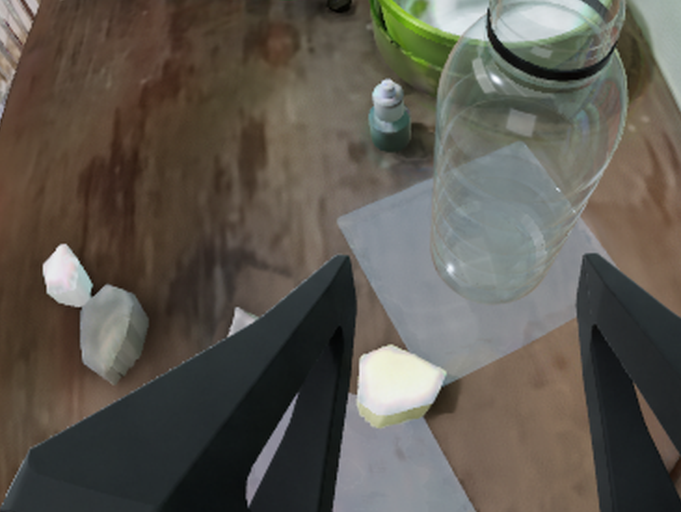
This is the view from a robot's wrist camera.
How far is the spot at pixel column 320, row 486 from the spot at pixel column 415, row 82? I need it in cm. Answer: 29.2
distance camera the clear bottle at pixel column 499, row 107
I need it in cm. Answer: 15.1
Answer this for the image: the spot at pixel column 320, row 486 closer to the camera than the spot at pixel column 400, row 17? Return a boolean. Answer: true
